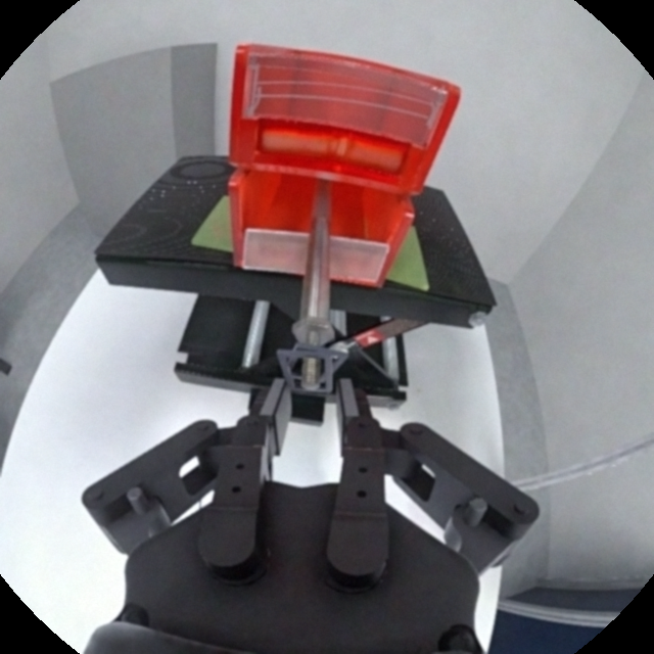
(1) camera to the spot at [615, 260] distance pls
(in millimetres) Answer in a sentence.
Solution: The spot at [615, 260] appears at a camera distance of 939 millimetres.
(2) Which is closest to the camera between the spot at [321, 221] and the red bin seen at [391, 119]? Answer in a sentence.
Solution: Looking at the spot at [321, 221] and the red bin seen at [391, 119], the camera sits closer to the red bin seen at [391, 119].
(3) farther from camera: the silver metal rod seen at [306, 331] or the spot at [349, 469]? Answer in a sentence.
Solution: Of the silver metal rod seen at [306, 331] and the spot at [349, 469], the one sitting further away is the silver metal rod seen at [306, 331].
